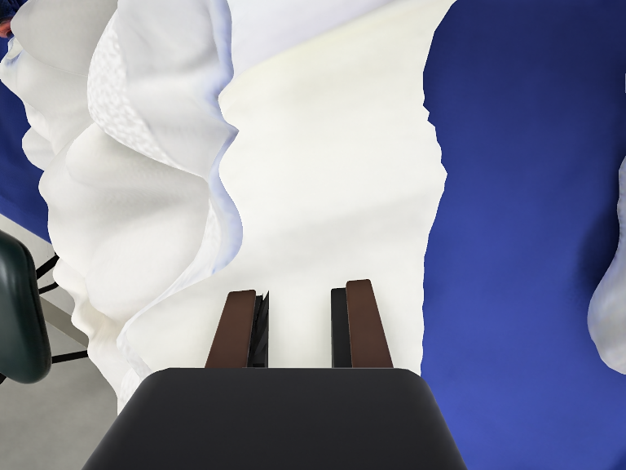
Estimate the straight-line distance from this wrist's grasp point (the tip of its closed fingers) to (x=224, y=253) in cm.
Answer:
3.0

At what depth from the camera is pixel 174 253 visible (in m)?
0.130

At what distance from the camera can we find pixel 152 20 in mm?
79

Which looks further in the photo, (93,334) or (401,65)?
(93,334)

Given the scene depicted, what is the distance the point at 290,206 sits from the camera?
0.297ft

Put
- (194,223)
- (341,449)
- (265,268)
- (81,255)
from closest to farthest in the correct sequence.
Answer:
1. (341,449)
2. (265,268)
3. (194,223)
4. (81,255)

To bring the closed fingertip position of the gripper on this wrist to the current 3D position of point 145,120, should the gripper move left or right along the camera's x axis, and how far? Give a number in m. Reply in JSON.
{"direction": "left", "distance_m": 0.030}

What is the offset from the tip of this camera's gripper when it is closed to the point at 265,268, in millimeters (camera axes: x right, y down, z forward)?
(-7, -8, -18)

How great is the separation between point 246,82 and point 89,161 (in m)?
0.062

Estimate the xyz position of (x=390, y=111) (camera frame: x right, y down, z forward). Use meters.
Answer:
(0.015, -0.024, 0.097)

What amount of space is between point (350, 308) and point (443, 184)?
30 mm

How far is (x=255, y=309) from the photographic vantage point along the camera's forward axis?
0.310 ft

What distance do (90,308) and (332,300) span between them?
0.327ft

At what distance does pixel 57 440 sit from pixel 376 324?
1818 millimetres

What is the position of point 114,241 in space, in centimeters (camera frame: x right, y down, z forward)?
(-5.5, 0.2, 13.8)

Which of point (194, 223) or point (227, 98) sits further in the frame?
point (194, 223)

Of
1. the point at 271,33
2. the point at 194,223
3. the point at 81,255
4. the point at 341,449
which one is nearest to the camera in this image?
the point at 341,449

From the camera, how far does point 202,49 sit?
0.081 meters

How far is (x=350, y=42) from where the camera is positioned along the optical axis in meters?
0.086

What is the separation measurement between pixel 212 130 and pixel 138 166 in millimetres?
40

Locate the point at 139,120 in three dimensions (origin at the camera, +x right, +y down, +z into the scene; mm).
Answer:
(-33, -22, 97)

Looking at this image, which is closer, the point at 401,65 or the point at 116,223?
the point at 401,65

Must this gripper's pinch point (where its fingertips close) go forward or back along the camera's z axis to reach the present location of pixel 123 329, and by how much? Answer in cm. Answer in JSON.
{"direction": "back", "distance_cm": 2.1}

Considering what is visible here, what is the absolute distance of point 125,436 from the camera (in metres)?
0.031

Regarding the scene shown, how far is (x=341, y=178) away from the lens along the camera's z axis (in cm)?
9.3

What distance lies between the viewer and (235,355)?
3.31 inches
